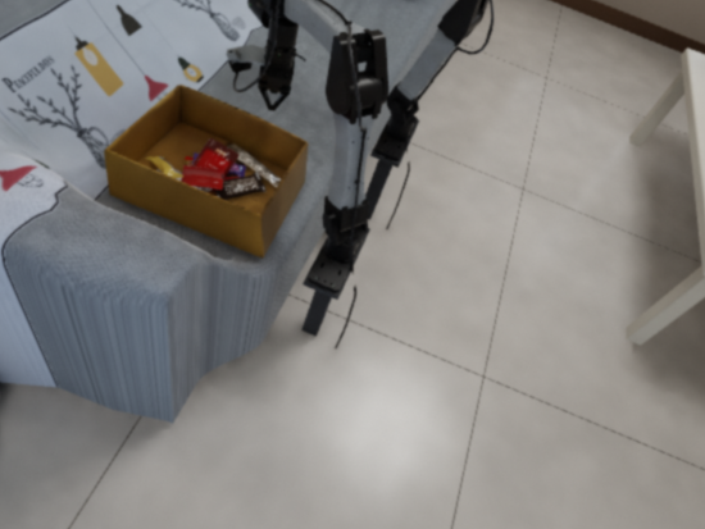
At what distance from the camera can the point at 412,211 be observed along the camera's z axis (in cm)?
178.2

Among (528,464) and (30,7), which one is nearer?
(30,7)

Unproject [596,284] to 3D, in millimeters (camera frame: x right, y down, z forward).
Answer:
(801, 67, 1762)

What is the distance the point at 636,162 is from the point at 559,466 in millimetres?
1420

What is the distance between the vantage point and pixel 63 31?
1.12m

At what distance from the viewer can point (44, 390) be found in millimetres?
1230

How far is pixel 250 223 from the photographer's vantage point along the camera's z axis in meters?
1.04

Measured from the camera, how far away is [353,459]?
1278 mm

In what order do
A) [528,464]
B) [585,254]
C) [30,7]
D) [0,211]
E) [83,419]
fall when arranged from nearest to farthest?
[0,211] < [30,7] < [83,419] < [528,464] < [585,254]

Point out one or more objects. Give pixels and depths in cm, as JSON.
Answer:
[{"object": "red flat packet", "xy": [204, 173], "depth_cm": 115.1}, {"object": "brown cardboard box", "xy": [251, 220], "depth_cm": 103.4}, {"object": "red drink sachet", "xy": [213, 149], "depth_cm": 117.9}, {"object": "dark brown snack pack", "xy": [255, 179], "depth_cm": 119.7}]

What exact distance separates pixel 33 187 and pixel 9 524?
26.45 inches

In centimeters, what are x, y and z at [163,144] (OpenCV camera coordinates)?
(-41.6, -26.6, 120.3)

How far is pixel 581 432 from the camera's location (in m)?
1.44

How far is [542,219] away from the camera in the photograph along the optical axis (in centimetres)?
189.1

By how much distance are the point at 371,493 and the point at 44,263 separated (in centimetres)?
83.5

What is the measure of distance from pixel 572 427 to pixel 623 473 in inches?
6.38

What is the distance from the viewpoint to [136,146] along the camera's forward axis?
1122 mm

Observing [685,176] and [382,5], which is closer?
[382,5]
